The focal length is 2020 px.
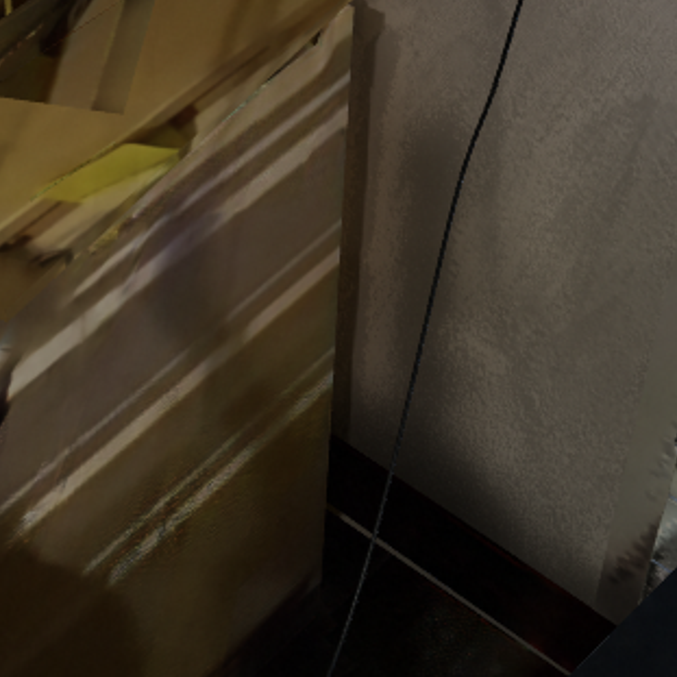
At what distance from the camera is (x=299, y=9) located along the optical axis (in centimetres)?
129.2

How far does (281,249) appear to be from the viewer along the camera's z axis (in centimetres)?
144.1

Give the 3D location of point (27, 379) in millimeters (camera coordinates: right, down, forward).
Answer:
(-195, 26, 1253)

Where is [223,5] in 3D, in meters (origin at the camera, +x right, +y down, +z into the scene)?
(-0.074, -0.214, 1.292)

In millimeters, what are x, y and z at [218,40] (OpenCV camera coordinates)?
(-75, -188, 1268)

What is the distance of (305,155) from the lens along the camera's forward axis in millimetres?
1397

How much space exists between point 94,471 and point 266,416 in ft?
0.702

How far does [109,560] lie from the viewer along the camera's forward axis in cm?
147.8

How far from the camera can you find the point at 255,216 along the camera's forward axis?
138.4cm

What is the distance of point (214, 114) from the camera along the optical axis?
4.003 ft

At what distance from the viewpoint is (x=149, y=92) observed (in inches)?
48.46

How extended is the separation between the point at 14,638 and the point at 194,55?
0.446 metres

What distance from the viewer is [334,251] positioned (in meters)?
1.511

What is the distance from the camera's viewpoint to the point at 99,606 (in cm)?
150.3
